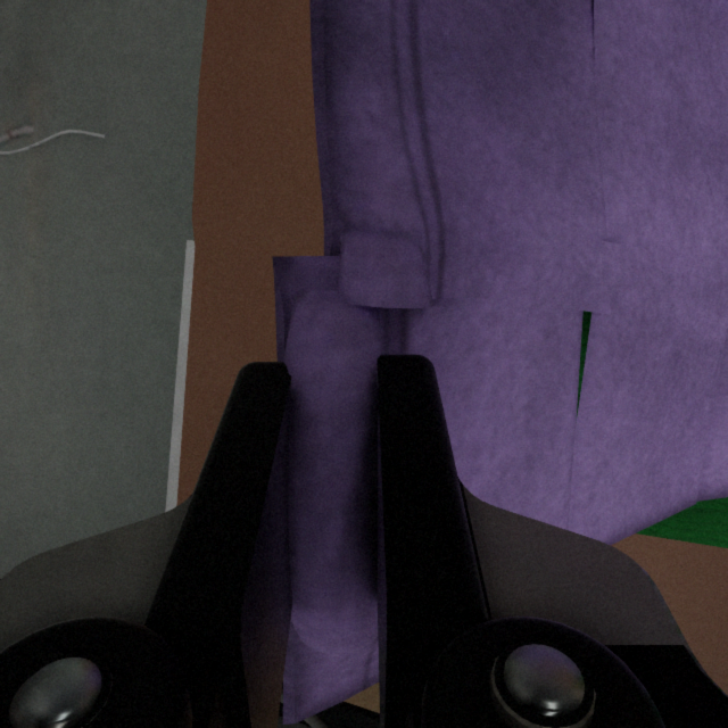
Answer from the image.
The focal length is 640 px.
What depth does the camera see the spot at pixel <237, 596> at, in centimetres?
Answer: 4.0 cm
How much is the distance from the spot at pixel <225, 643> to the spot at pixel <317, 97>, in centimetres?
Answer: 7.8 cm
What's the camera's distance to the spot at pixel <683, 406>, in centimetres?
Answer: 17.6 cm
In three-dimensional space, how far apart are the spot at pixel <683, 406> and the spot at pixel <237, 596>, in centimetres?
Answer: 16.7 cm
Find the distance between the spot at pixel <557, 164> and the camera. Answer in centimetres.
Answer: 12.9 cm
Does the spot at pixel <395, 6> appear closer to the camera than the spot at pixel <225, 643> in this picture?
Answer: no
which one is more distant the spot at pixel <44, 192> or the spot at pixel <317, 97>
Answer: the spot at pixel <44, 192>
